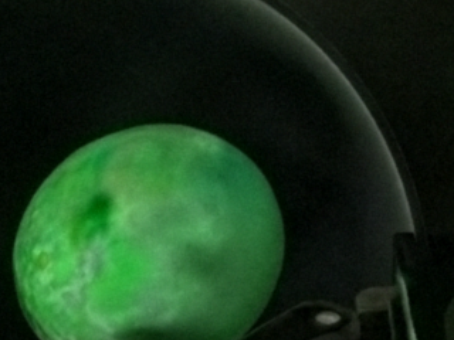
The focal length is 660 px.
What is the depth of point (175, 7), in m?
0.203
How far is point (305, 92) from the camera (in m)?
0.211
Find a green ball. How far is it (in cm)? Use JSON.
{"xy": [111, 268], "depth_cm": 16.3}
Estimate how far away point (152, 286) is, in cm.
16.4
